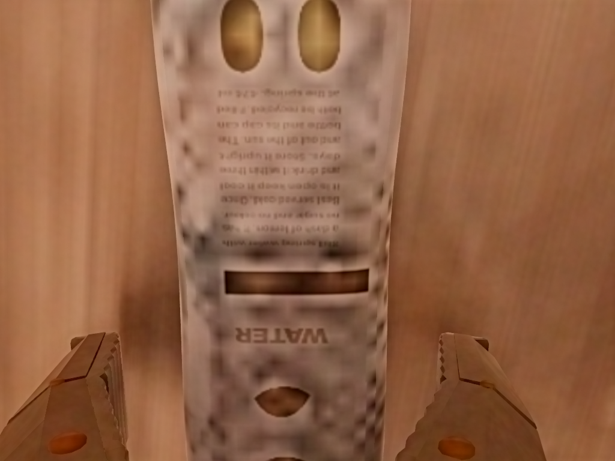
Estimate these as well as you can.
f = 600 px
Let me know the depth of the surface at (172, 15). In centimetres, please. 12.6 centimetres
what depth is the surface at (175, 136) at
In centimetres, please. 13.5 centimetres
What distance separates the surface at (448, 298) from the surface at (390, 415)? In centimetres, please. 4.9 centimetres
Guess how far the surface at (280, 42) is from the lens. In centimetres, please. 12.6 centimetres
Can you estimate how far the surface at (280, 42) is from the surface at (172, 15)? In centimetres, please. 2.4 centimetres
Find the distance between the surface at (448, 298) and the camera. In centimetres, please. 20.4 centimetres
